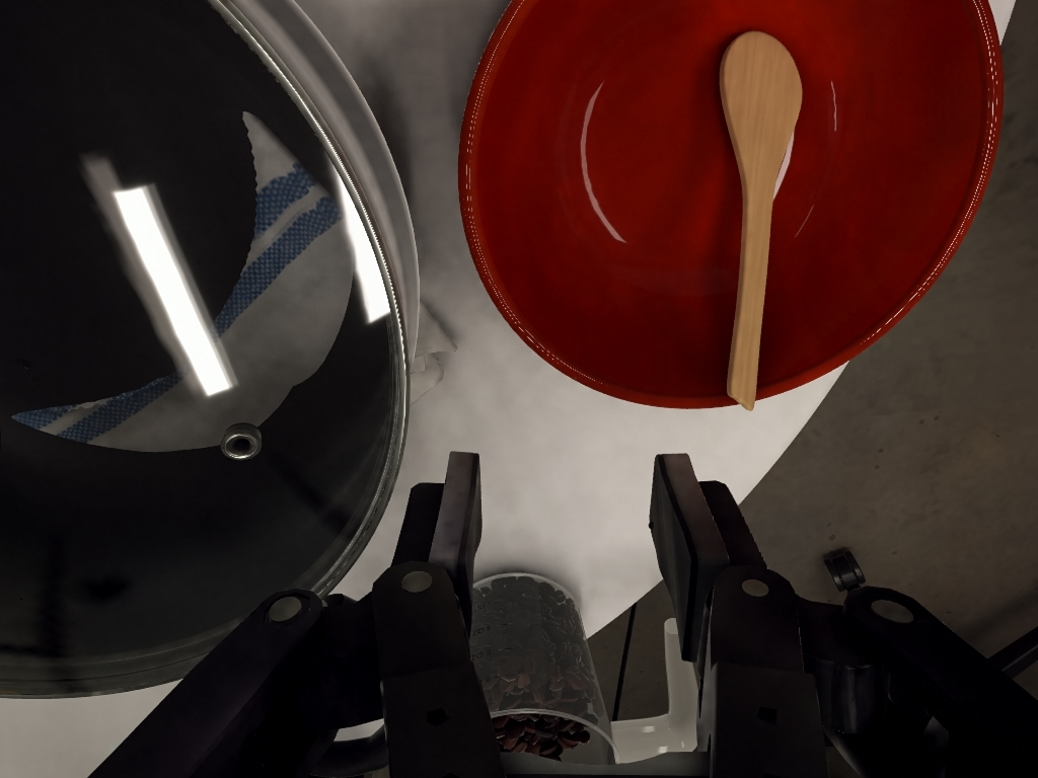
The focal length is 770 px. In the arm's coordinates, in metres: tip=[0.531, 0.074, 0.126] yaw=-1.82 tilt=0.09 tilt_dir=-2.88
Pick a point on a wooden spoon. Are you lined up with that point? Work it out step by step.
Wooden spoon: pixel (746, 63)
Where the gripper would land: (532, 272)
Error right in the picture ≈ 0.072 m
Error up in the picture ≈ 0.064 m
Picture right, in the arm's axes = (cos(yaw), sin(yaw)) = (cos(-1.82), sin(-1.82)) = (-0.247, -0.969)
Picture up, in the arm's axes = (-sin(yaw), cos(yaw)) = (0.969, -0.247)
Move = error right × picture right + error up × picture up = 0.072 × (-0.247, -0.969) + 0.064 × (0.969, -0.247) = (0.044, -0.086) m
New position = tip + move = (0.531, 0.074) + (0.044, -0.086) = (0.575, -0.012) m
Length of the move = √(0.044² + (-0.086)²) = 0.097 m
Lined up (within 0.02 m)? 0.097 ≥ 0.02, so no
